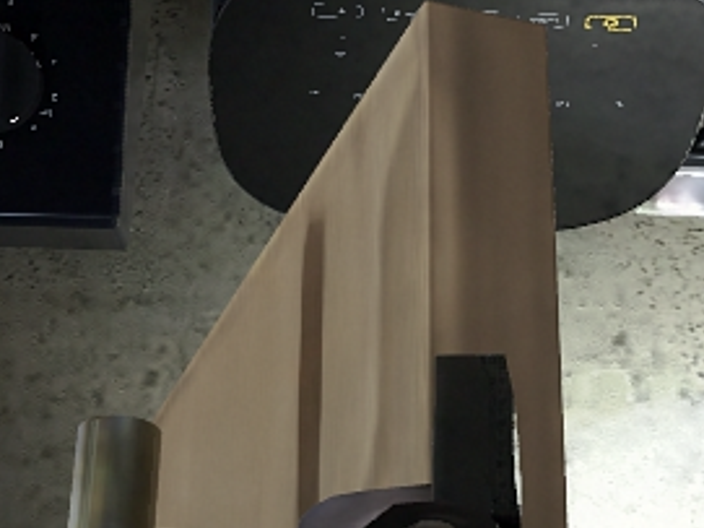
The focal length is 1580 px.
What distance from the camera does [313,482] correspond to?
0.240 meters

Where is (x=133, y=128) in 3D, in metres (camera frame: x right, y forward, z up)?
(-0.122, 0.886, 0.076)

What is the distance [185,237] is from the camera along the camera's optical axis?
0.957 meters

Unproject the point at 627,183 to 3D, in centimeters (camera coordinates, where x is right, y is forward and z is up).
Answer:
(15.3, 87.1, 4.5)

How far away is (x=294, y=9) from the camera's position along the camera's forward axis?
2.428 ft

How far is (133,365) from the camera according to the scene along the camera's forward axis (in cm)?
92.1

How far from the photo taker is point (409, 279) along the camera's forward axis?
20.9cm

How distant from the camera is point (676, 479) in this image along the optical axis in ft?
2.968

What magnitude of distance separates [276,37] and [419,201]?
0.561m

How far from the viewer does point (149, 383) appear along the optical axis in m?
0.917

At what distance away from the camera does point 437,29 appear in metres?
0.220

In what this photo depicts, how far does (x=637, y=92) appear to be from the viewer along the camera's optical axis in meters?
0.793

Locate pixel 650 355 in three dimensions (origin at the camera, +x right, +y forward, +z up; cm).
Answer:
(17.8, 93.7, -5.4)

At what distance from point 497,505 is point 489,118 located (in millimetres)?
95
